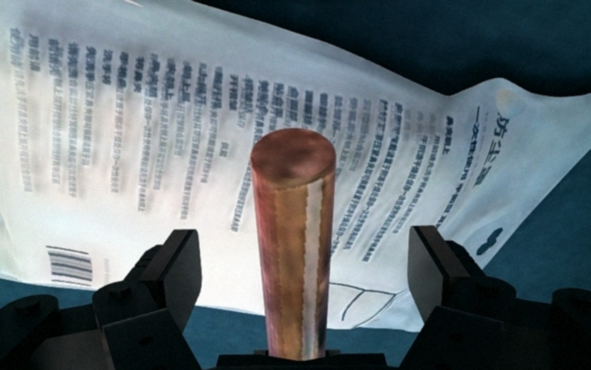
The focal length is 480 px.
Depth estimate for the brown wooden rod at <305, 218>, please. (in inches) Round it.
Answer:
5 inches.
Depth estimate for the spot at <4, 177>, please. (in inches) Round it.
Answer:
9 inches.
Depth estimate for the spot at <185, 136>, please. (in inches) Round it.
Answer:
9 inches.
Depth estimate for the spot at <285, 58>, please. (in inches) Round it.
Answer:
9 inches.
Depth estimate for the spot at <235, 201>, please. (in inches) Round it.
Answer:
10 inches.
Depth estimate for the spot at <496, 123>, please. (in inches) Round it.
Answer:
10 inches.
